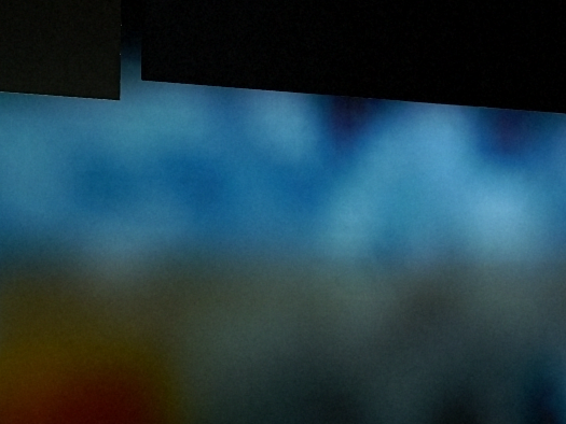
Any idea how far the surface at column 454, row 209 is from the surface at column 107, row 221 (mm)?
Answer:
425 millimetres
Work out how far the surface at column 116, row 36 is from the camera's viewpoint. Measure in mm.
Answer:
748 millimetres
The surface at column 454, row 209 is how far from the camera (mm)?
Answer:
858 millimetres
Say how far the surface at column 116, row 36 is from the surface at column 85, row 101. Measure in mm.
Answer:
83 millimetres
Check whether the distance from the camera to the surface at column 107, row 221 exceeds 2000 millimetres. (Y/N)
Answer:
N
Is the surface at column 463, row 252 more than 520 millimetres from where the picture was taken? (Y/N)
Answer:
Y
How far away from the viewer does the surface at column 85, row 101 sit (mm)?
Answer:
728 millimetres
